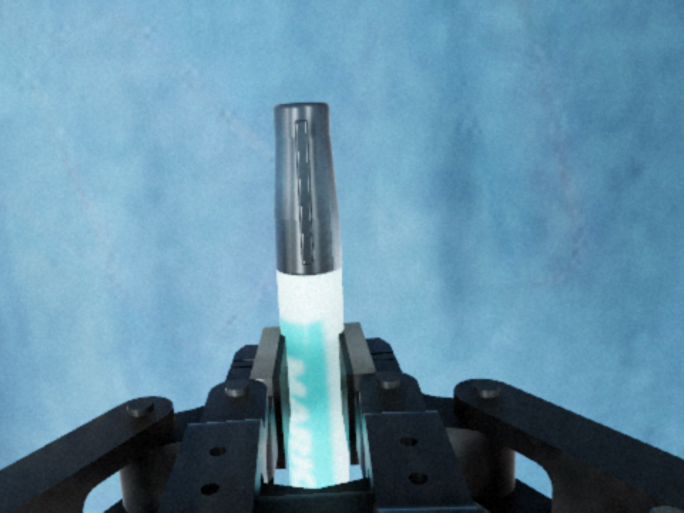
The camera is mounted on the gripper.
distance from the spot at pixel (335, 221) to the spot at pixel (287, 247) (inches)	0.5
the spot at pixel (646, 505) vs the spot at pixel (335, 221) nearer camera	spot at pixel (646, 505)
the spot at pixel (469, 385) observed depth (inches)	4.4
